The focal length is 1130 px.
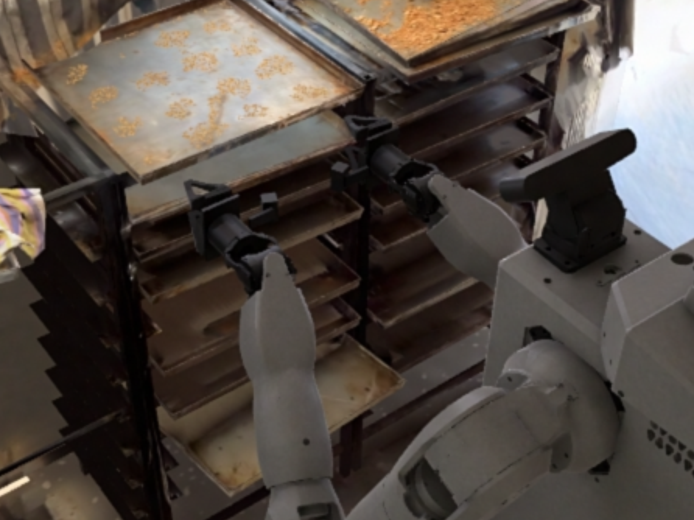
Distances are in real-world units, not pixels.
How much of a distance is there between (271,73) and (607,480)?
1056 millimetres

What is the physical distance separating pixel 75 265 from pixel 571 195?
1.056m

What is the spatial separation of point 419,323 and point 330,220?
681 mm

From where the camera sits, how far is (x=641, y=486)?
125.5cm

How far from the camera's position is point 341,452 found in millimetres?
2701

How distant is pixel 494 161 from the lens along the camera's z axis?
7.852ft

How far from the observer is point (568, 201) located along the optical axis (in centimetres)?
126.2

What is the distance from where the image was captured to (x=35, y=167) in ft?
6.769

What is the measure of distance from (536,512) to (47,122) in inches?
40.98

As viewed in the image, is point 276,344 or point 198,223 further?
point 198,223

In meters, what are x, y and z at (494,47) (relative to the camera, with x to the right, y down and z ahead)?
(0.273, -0.394, 2.099)

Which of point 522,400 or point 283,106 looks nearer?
point 522,400

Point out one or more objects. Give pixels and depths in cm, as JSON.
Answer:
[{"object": "crumb tray", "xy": [431, 25], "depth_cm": 217.3}, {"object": "cloth rag", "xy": [2, 210], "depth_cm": 168.1}, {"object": "metal baking tray", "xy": [159, 109], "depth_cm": 196.8}, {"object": "metal tray rack", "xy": [131, 458], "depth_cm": 232.9}]

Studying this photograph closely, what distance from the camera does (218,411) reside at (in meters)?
2.296

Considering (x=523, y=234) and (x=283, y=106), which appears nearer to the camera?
(x=283, y=106)

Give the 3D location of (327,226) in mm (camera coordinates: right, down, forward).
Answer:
(-37, -63, 2126)

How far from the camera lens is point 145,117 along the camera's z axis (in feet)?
6.397

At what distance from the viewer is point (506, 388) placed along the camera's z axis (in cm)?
130.2
